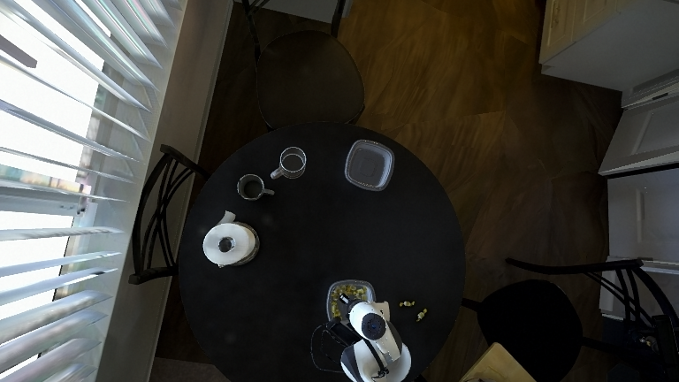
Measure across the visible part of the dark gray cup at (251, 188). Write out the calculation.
True span ~ 9.4 cm
Edges: (241, 177), (260, 197)
Span in the image = sqrt((260 - 241)**2 + (197 - 177)**2) = 28 px
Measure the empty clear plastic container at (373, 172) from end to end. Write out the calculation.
True span ~ 17.9 cm
Edges: (362, 188), (377, 142)
Span in the image = sqrt((377 - 362)**2 + (188 - 142)**2) = 48 px
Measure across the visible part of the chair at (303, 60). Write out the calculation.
True span ~ 43.5 cm
Edges: (255, 69), (349, 53)
Span in the image = sqrt((349 - 255)**2 + (69 - 53)**2) = 95 px
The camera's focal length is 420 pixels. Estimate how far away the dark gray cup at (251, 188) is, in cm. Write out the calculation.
Depth = focal length * true span / span in the image = 420 * 9.4 / 28 = 141.0 cm
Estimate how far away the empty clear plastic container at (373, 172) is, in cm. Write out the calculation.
Depth = focal length * true span / span in the image = 420 * 17.9 / 48 = 156.6 cm
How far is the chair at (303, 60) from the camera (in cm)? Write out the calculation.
Depth = focal length * true span / span in the image = 420 * 43.5 / 95 = 192.3 cm
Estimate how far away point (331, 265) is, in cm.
154.9
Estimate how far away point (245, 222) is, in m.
1.524
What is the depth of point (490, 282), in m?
2.399
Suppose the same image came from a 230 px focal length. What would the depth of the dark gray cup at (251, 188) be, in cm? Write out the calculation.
Depth = focal length * true span / span in the image = 230 * 9.4 / 28 = 77.2 cm
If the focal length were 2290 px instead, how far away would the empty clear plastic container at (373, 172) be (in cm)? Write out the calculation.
Depth = focal length * true span / span in the image = 2290 * 17.9 / 48 = 854.0 cm
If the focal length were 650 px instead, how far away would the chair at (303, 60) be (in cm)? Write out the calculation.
Depth = focal length * true span / span in the image = 650 * 43.5 / 95 = 297.6 cm
